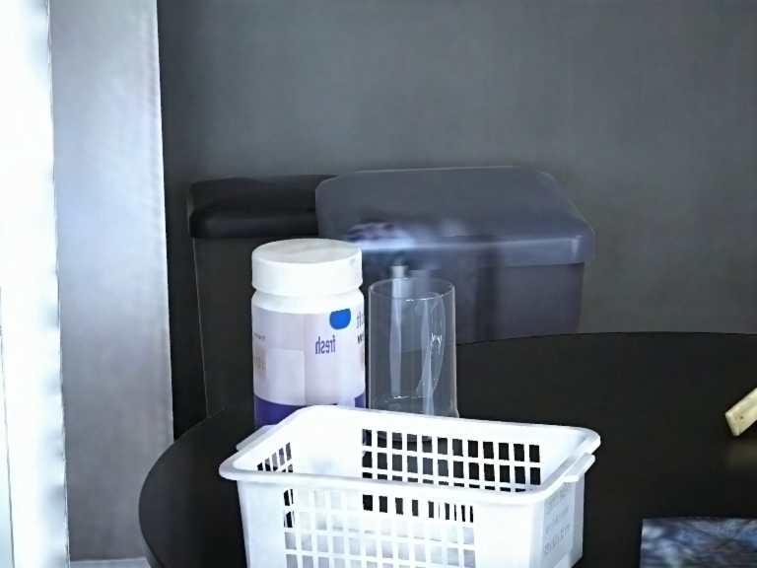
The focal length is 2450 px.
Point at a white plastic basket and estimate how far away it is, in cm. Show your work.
Position in the image: (328, 518)
Opposite edges: (237, 486), (584, 486)
Size in the image = 584 - 237 = 347 px
Real size: about 29.6 cm
Distance = focal length * real size / size in the image = 2450 * 29.6 / 347 = 209.0 cm
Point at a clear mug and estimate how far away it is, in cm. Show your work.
Position in the image: (420, 375)
Opposite edges: (368, 347), (455, 347)
Size in the image = 455 - 368 = 87 px
Real size: about 8.7 cm
Distance = focal length * real size / size in the image = 2450 * 8.7 / 87 = 245.0 cm
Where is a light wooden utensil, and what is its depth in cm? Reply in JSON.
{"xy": [735, 416], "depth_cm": 245.3}
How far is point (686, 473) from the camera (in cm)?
235.3
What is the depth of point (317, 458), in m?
2.209
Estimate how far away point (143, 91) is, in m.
3.784
